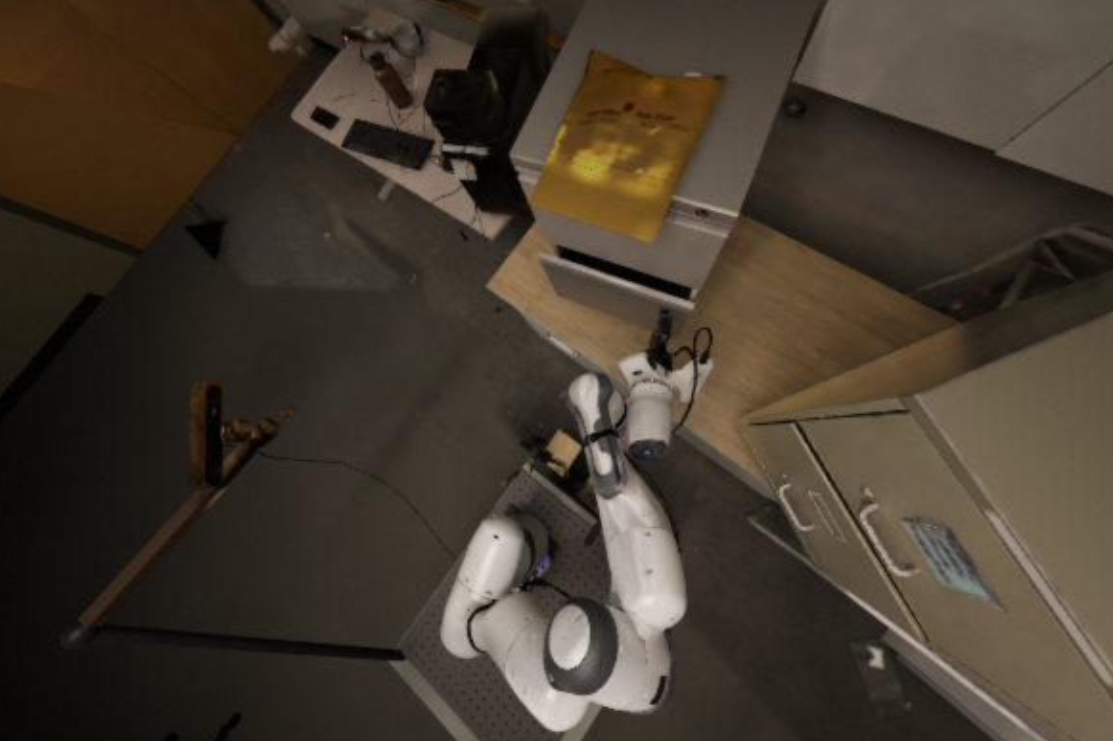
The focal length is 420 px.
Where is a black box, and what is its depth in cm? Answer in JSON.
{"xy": [454, 94], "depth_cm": 116.9}
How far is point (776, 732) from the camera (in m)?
1.632
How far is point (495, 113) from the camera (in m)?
1.232
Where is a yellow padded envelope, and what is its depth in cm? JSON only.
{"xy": [596, 179], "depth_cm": 64.9}
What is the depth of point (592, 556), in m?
1.117
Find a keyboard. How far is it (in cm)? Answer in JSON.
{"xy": [372, 138], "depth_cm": 191.1}
